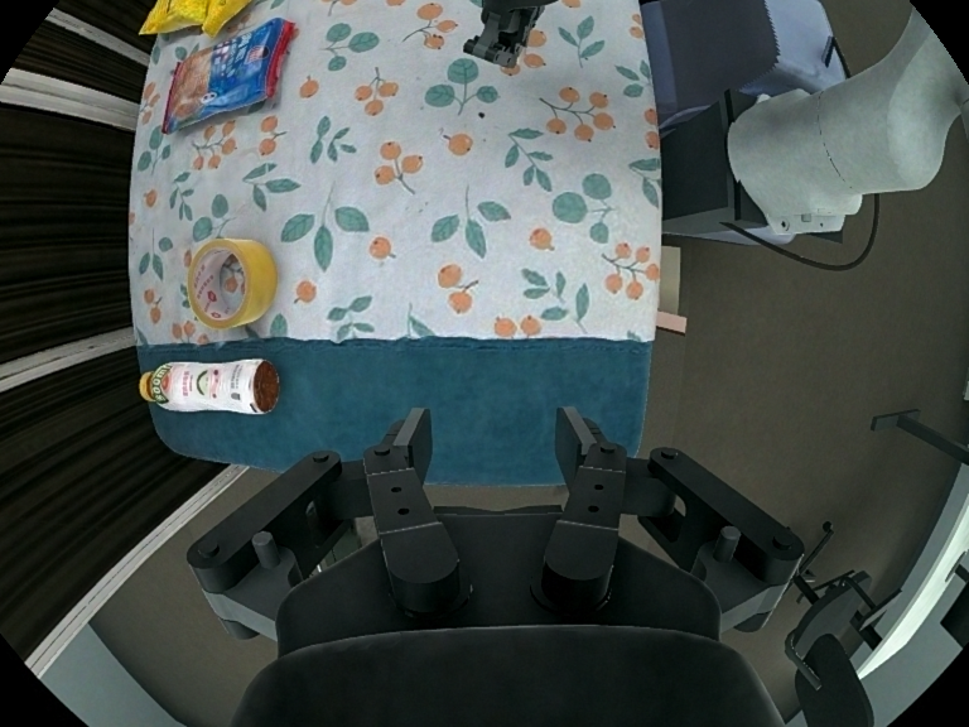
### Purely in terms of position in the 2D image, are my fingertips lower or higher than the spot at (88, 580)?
higher

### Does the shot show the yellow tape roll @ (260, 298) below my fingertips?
no

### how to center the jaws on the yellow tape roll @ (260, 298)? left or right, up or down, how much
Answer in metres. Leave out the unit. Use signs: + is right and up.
[-0.243, 0.044]

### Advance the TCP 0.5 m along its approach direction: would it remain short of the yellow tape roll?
no

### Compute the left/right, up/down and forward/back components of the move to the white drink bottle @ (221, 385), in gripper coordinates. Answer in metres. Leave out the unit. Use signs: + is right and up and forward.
[-0.295, -0.045, 0.194]

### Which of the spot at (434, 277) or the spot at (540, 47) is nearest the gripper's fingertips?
spot at (434, 277)

